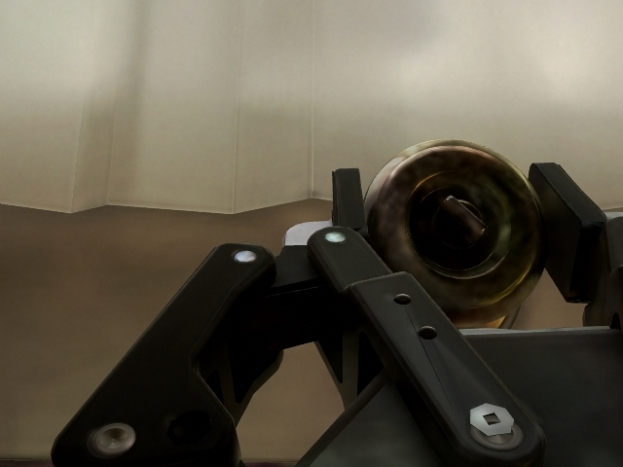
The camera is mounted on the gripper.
In camera coordinates, the spot at pixel (287, 246) has a depth of 132 millimetres.
The photo places the spot at pixel (361, 308) at a depth of 97 millimetres.
The 3D distance between the spot at pixel (54, 370) and the spot at pixel (397, 56) comes to 158 millimetres.
The camera sees the spot at pixel (397, 56) at a depth of 212 millimetres.
The spot at pixel (497, 159) lies at roughly 152 millimetres from the camera.
From the viewpoint of this photo, the spot at pixel (46, 414) is 194 millimetres away.
Measured from the camera, the spot at pixel (54, 370) is 198 millimetres away.
